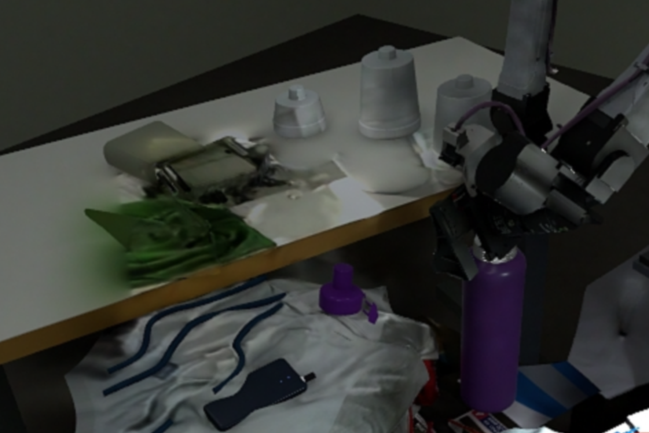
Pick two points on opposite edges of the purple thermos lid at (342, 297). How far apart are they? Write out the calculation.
True size ≈ 7.9 cm
Edge pixels: (342, 264), (342, 316)
Apparent size = 316 - 264 = 52 px
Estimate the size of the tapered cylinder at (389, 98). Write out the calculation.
True size ≈ 17.3 cm
Edge pixels: (389, 45), (389, 140)
Apparent size = 140 - 45 = 95 px
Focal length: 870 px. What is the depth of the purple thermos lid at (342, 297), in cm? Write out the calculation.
Depth = focal length × true size / apparent size = 870 × 7.9 / 52 = 132.2 cm
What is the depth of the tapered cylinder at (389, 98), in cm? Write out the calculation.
Depth = focal length × true size / apparent size = 870 × 17.3 / 95 = 158.4 cm
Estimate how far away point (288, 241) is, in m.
1.375
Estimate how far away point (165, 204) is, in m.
1.501
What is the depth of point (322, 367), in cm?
124.2
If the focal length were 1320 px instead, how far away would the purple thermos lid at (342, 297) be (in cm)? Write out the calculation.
Depth = focal length × true size / apparent size = 1320 × 7.9 / 52 = 200.5 cm
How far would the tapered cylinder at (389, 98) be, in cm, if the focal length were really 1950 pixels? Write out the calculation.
Depth = focal length × true size / apparent size = 1950 × 17.3 / 95 = 355.1 cm
